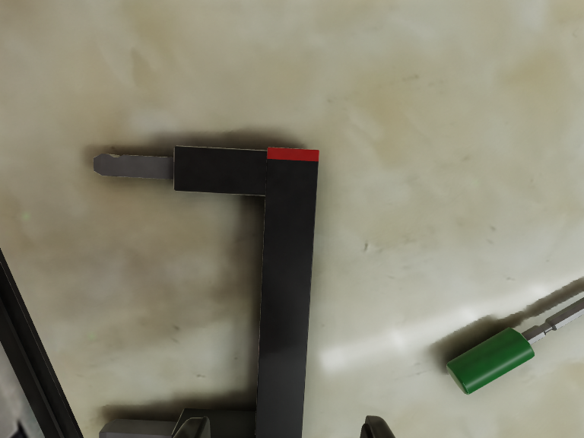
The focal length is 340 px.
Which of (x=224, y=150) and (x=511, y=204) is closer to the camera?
(x=224, y=150)

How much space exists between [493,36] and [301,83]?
0.077 meters

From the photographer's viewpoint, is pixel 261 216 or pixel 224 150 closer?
pixel 224 150

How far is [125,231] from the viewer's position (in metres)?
0.136

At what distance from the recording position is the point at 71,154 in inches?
5.16

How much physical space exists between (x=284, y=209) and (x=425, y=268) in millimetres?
68

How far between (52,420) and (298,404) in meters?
0.170

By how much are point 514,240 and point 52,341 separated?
7.79 inches

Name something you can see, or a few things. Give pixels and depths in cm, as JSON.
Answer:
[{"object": "green-handled rod", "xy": [463, 372], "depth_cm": 13.5}]

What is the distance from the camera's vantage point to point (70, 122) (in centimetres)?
13.0

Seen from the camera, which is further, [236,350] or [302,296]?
[236,350]

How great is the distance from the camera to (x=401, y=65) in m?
0.131

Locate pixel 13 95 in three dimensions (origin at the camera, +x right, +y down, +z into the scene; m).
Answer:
(-0.106, -0.047, 0.128)

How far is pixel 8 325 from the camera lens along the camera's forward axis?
0.192 metres

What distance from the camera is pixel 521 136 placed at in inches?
5.34

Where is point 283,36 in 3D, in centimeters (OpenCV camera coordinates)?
(-0.3, -7.0, 12.8)

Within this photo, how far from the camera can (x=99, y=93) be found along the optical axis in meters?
0.129

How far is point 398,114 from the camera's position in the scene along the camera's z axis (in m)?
0.133
